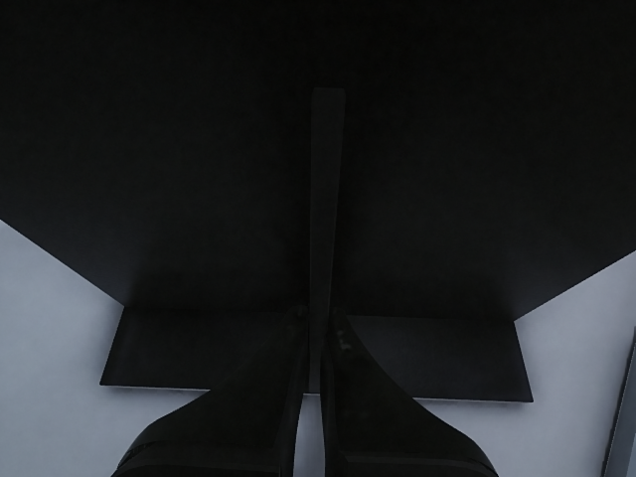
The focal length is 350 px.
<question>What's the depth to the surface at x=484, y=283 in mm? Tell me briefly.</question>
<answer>109 mm from the camera.</answer>
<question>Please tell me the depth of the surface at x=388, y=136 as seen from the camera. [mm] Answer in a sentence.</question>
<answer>That's 58 mm.</answer>
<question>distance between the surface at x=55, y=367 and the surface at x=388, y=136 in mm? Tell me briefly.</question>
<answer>Approximately 155 mm.</answer>
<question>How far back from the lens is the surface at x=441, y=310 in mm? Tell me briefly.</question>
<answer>Somewhere near 132 mm.</answer>
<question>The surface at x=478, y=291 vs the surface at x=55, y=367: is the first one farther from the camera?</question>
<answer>nope</answer>
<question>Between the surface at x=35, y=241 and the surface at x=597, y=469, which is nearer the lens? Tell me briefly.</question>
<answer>the surface at x=35, y=241</answer>
